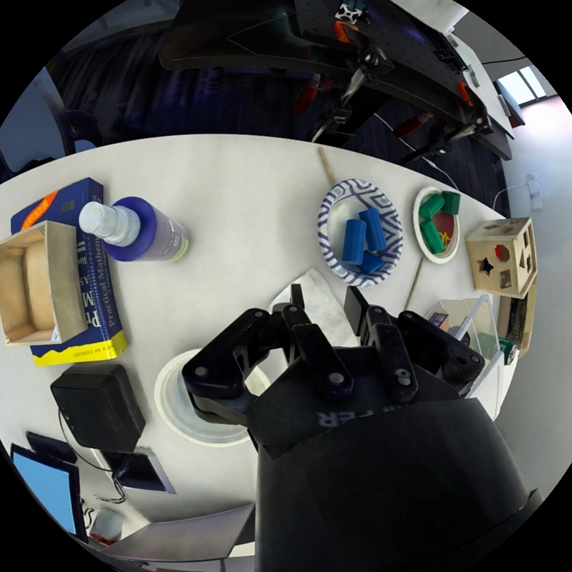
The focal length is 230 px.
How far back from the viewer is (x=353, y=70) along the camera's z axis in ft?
0.515

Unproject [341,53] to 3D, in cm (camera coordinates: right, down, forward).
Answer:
(5.9, -25.6, 15.2)

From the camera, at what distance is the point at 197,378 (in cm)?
7.1

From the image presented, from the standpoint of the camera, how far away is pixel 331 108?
0.698ft

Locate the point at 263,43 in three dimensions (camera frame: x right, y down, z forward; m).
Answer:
(-0.024, -0.243, 0.134)

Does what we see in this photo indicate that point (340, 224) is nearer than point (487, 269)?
Yes

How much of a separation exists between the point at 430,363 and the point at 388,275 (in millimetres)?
223

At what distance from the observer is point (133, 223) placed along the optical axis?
0.127 metres

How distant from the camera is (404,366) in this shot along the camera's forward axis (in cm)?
7.4

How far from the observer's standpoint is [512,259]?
292mm

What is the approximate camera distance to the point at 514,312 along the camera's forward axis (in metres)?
0.447

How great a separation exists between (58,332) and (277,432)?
25.5cm

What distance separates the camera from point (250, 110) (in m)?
0.946

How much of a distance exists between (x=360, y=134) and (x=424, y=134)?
646mm

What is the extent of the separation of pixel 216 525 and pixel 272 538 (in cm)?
50.7

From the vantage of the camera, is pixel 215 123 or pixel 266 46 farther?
pixel 215 123
